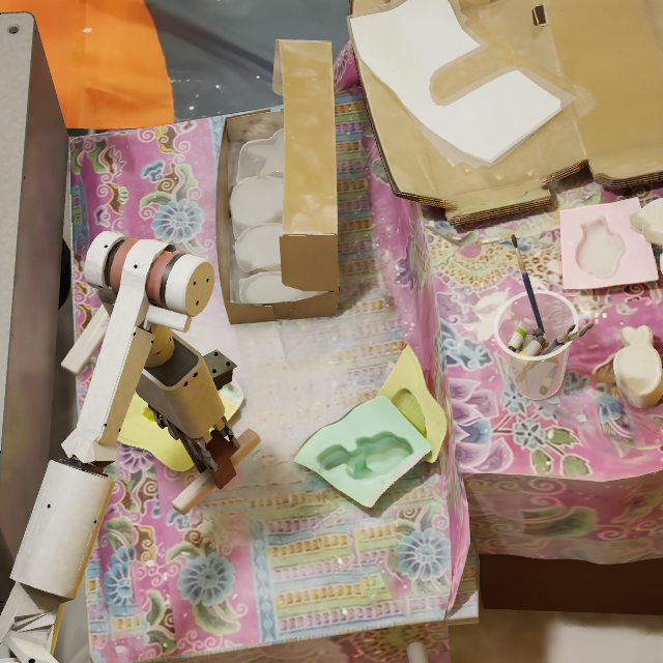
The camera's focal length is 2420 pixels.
The green silicone mold located at [337, 454] is at a depth of two hundred twenty-four centimetres.
The estimated depth of the plaster fish located at [638, 364] from the camera is two hundred eleven centimetres.
Measured from the camera, the pink mold located at [607, 235] is two hundred twenty-one centimetres away.
The photo places point [217, 189] at a depth of two hundred thirty-six centimetres.
The camera depth at point [369, 342] is two hundred thirty-one centimetres.
